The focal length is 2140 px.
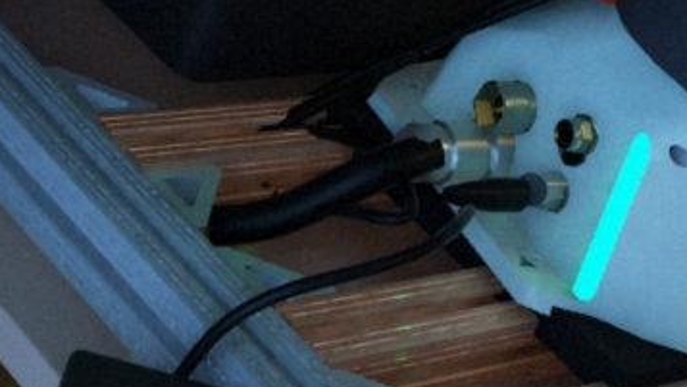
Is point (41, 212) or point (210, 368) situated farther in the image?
point (41, 212)

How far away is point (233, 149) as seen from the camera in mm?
909

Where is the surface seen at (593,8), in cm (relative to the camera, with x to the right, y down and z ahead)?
(10.6, -7.9, 91.2)

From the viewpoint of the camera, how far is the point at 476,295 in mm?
888

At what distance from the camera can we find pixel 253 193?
3.057ft

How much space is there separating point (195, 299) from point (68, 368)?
0.221 ft

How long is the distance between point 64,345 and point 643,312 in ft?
0.784

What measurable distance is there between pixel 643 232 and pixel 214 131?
0.637 feet

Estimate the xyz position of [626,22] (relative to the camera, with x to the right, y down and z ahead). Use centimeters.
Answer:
(11.6, -7.0, 87.9)

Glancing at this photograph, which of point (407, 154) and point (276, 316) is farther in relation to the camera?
point (407, 154)

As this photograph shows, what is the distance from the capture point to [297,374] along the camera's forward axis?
0.792 meters

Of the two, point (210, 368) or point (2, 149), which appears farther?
point (2, 149)

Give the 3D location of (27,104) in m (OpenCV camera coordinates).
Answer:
(-0.129, -0.036, 0.876)

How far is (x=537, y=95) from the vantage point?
91.1 centimetres

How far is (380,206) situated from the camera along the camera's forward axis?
0.997 metres

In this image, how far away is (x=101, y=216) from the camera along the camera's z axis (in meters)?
0.830

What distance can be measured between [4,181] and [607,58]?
0.252 m

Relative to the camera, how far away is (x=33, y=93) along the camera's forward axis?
0.892 m

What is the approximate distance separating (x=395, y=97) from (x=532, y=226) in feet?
0.332

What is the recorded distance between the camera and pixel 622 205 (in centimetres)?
86.3

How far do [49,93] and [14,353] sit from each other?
12.5 cm
